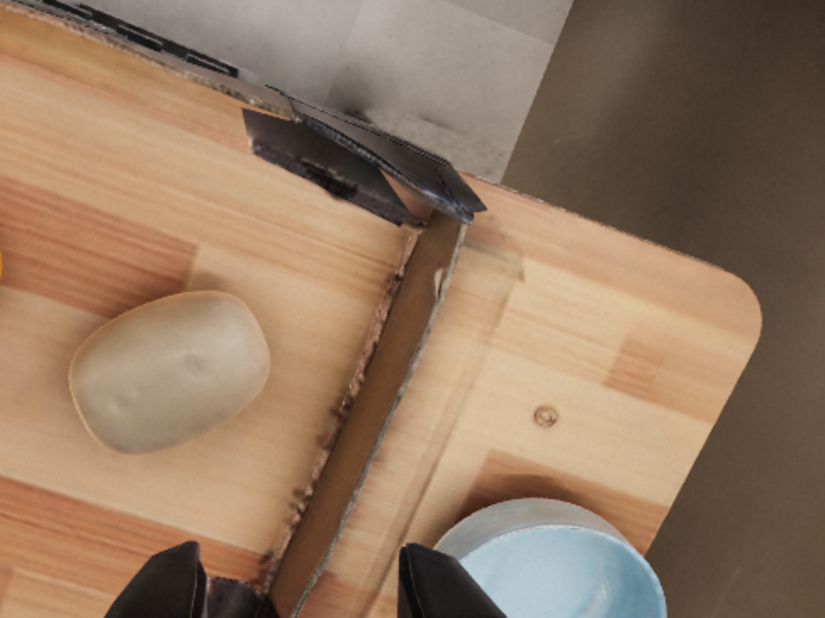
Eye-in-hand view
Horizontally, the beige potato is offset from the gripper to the left.
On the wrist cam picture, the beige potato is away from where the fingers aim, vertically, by 0.033 m up.
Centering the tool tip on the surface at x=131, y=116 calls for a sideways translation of 0.046 m left.
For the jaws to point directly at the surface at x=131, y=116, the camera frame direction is up.
